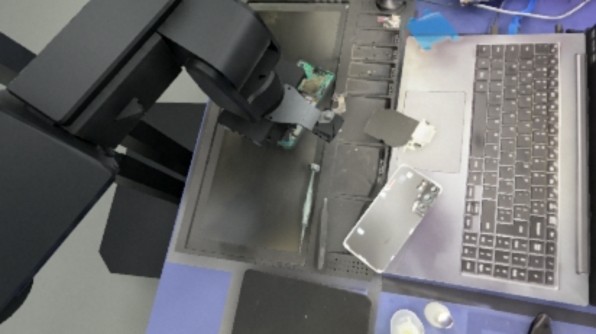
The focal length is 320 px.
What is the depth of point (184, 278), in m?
0.470
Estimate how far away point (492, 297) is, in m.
0.408
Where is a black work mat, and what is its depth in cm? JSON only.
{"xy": [222, 219], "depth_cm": 47.9}
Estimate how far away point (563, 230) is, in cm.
38.8
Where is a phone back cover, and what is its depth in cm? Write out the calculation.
Position in the image: (407, 190)
Endpoints: (361, 260), (424, 174)
Apparent size = sqrt((424 - 361)^2 + (260 - 174)^2) = 107 px
Real size ≈ 14.3 cm
Distance from the camera = focal length * real size / apparent size = 320 * 14.3 / 107 = 42.8 cm
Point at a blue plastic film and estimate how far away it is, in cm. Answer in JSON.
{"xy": [439, 31], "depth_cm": 49.5}
